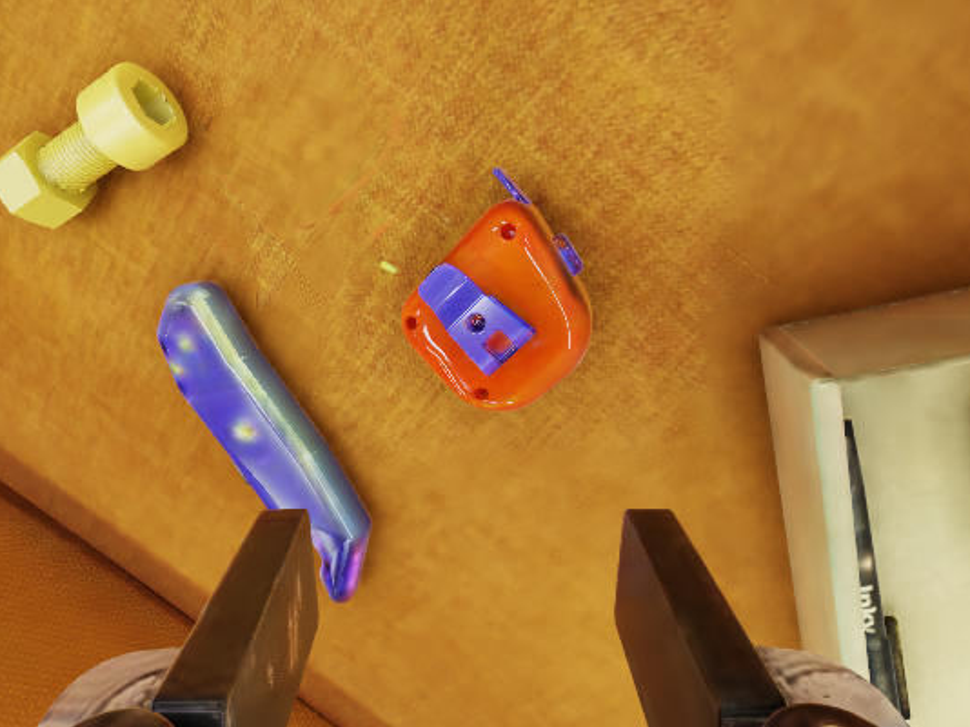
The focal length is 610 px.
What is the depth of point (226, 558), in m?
0.291
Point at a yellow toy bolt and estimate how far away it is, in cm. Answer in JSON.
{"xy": [108, 122], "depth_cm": 18.9}
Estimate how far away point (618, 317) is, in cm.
20.6
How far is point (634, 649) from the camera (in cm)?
8.5
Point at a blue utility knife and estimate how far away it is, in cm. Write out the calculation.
Pixel: (275, 457)
Edges: (169, 292), (361, 575)
Apparent span = sqrt((361 - 169)^2 + (575 - 292)^2) = 342 px
Physical span: about 13.2 cm
Depth = focal length * physical span / apparent span = 610 * 13.2 / 342 = 23.5 cm
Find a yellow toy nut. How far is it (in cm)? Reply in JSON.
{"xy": [31, 188], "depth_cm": 20.6}
